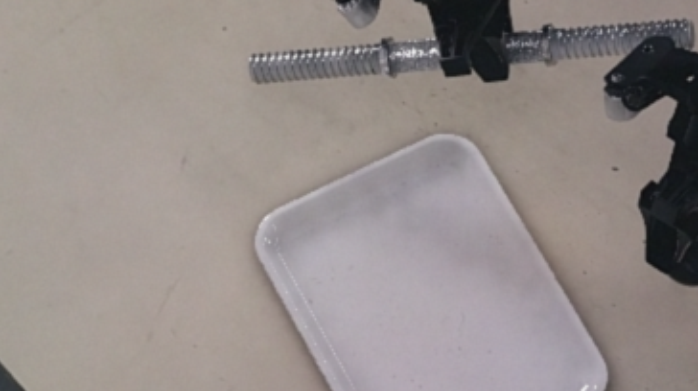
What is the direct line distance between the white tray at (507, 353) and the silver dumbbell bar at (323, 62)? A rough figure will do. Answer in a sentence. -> The Euclidean distance from the white tray at (507, 353) to the silver dumbbell bar at (323, 62) measures 0.3 m.
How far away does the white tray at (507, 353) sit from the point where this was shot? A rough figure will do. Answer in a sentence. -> The distance from the camera to the white tray at (507, 353) is 2.6 m.
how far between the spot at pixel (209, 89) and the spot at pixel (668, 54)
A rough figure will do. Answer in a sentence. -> A straight line from the spot at pixel (209, 89) to the spot at pixel (668, 54) would be 0.4 m long.
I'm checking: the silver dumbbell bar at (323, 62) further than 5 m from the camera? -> Nope.
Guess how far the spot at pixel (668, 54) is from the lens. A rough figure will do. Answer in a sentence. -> The camera is separated from the spot at pixel (668, 54) by 2.4 m.
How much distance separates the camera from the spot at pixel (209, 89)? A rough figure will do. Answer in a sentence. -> Measured from the camera, the spot at pixel (209, 89) is 2.7 m away.
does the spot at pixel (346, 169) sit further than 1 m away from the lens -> Yep.
